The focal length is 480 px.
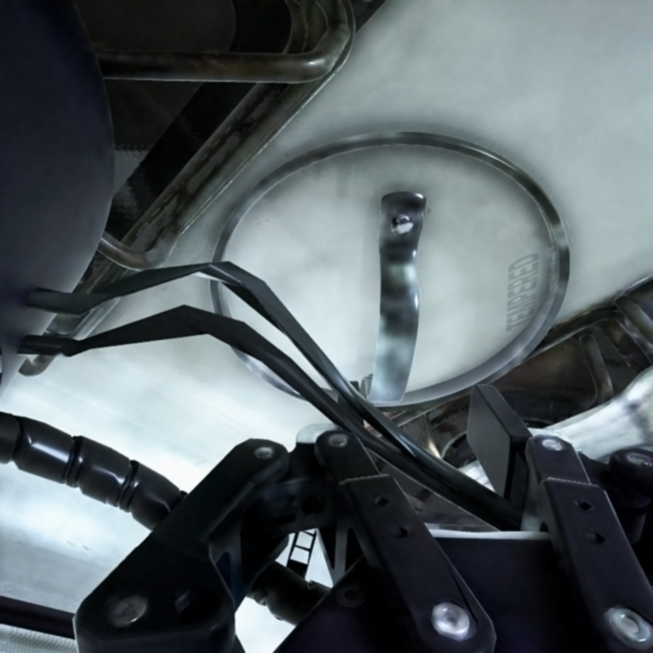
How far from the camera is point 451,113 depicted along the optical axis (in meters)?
0.175

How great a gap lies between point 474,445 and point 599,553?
8.0 cm

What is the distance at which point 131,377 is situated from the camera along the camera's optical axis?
0.281 meters

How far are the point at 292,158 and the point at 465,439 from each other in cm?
25.0

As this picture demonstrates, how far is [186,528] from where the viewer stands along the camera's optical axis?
90 millimetres

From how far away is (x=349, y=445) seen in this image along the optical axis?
11.9 cm

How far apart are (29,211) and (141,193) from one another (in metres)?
0.133

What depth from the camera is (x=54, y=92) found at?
3.90 inches

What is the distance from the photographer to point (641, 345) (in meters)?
0.251

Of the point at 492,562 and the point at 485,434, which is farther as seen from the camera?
the point at 485,434

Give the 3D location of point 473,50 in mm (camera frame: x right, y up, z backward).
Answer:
(49, 92, -161)

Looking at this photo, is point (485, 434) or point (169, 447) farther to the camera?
point (169, 447)

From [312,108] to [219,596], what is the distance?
15.8cm

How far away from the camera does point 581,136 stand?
0.591 feet

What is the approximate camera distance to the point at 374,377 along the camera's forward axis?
7.96 inches

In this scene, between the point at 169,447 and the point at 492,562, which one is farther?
the point at 169,447

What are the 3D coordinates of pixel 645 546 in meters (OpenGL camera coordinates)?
(0.079, -0.054, -0.119)

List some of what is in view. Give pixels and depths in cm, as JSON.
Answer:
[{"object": "grate", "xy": [259, 67], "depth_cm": 13.3}]
